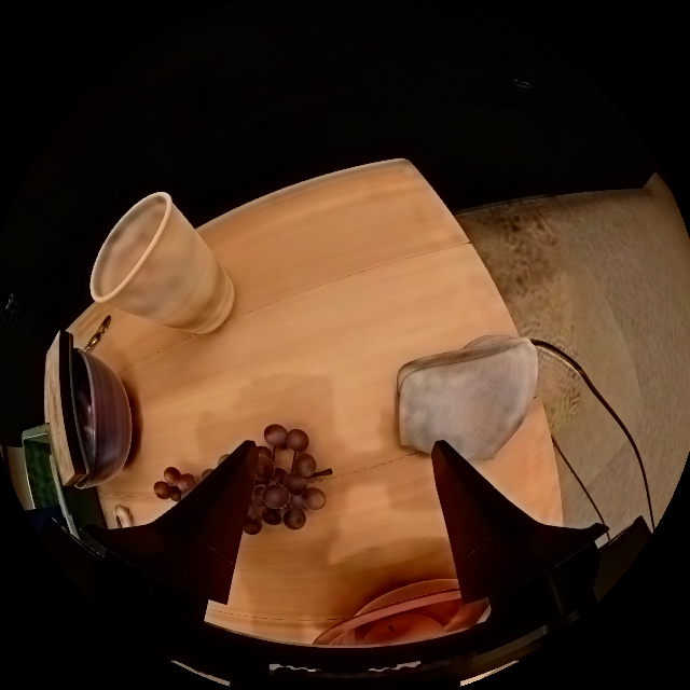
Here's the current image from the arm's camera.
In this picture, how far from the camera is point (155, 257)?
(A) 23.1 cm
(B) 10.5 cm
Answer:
(B)
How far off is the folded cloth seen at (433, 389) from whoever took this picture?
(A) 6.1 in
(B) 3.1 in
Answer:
(A)
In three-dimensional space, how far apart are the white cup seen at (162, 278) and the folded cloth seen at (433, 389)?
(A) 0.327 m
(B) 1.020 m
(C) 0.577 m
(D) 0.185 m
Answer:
(D)
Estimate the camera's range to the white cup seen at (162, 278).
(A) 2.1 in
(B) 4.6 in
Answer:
(B)
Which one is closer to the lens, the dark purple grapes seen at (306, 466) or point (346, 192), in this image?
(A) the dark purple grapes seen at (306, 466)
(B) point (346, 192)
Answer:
(A)
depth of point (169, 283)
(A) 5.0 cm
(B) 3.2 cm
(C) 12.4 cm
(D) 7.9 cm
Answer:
(C)
